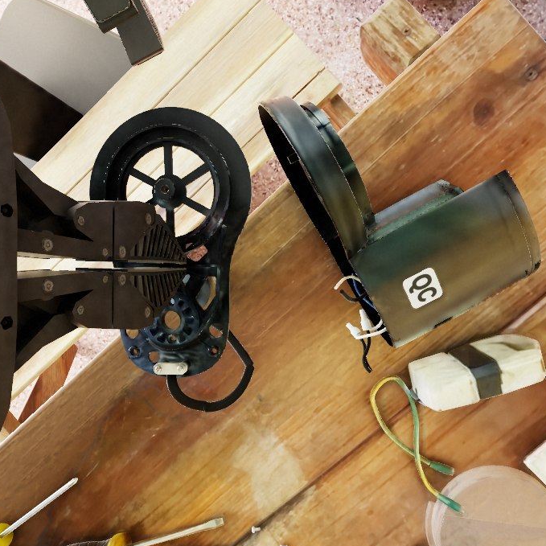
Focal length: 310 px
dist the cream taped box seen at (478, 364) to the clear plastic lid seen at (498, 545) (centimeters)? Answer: 16.0 centimeters
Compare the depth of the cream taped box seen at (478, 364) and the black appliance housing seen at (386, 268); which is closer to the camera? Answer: The black appliance housing
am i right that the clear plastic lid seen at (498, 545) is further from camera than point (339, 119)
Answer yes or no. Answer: No
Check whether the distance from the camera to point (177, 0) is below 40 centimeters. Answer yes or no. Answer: No
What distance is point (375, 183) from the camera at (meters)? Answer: 0.286 meters
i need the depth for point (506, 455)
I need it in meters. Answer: 0.276 meters
